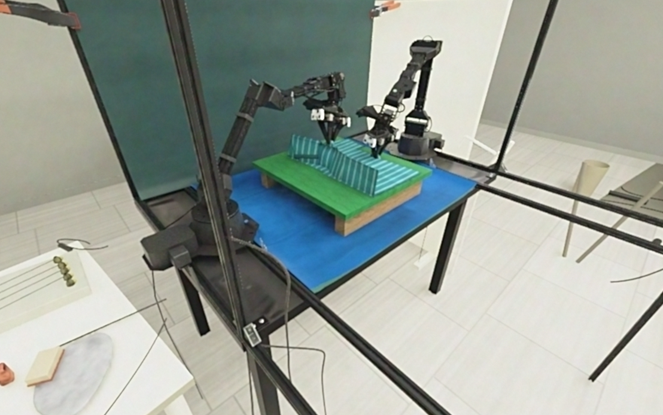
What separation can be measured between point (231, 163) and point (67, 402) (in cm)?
56.7

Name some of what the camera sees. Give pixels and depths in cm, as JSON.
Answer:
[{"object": "cream rectangular block", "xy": [41, 370], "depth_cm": 53.0}, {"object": "green platform", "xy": [309, 184], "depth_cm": 98.5}]

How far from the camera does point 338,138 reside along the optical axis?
1374 millimetres

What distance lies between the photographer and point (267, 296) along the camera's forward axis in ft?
2.325

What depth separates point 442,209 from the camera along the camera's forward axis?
1.055 meters

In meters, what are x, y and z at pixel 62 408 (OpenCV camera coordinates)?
(-0.453, 0.339, 0.496)

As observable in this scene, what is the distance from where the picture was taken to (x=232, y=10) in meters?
1.031

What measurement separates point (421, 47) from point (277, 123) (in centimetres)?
63.5

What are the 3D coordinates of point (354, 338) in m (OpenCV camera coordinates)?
(0.046, 0.258, 0.595)

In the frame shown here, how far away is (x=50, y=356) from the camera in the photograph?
553 mm

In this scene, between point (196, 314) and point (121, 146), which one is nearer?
point (121, 146)

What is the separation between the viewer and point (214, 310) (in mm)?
690

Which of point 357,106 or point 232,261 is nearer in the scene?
point 232,261

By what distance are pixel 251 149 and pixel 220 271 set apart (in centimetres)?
64.9

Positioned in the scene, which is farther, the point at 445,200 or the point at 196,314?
the point at 196,314

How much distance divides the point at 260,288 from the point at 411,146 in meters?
0.918

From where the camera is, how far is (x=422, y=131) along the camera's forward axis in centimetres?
131.6

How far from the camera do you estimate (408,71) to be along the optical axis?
108.0 cm
